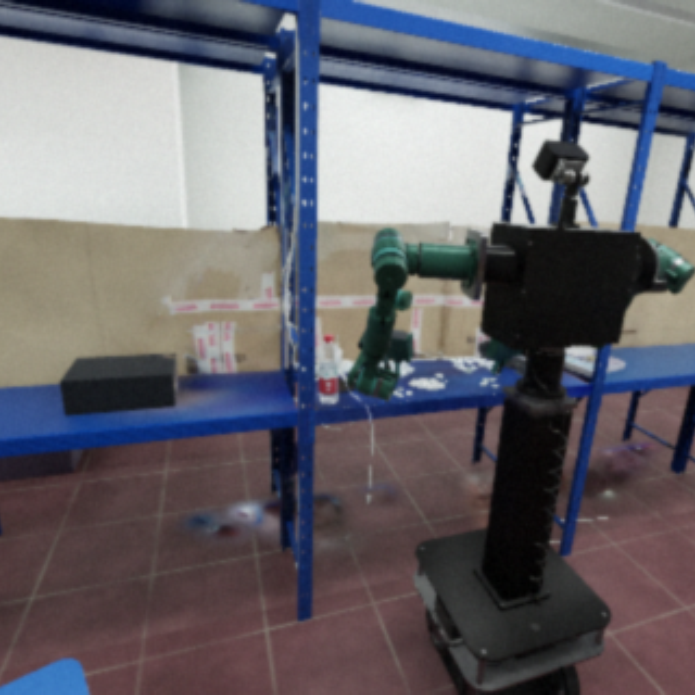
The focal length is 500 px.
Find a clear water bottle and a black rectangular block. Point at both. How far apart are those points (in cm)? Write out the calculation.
Clear water bottle: pixel (329, 359), depth ~ 158.0 cm
Black rectangular block: pixel (109, 381), depth ~ 144.4 cm
Difference across the image ~ 62.1 cm
Depth difference = 158.0 - 144.4 = 13.6 cm
Distance = sqrt(difference across the image**2 + depth difference**2) = sqrt(62.1**2 + 13.6**2) = 63.6 cm
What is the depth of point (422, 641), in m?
1.759
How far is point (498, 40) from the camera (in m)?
1.441
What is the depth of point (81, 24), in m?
1.587
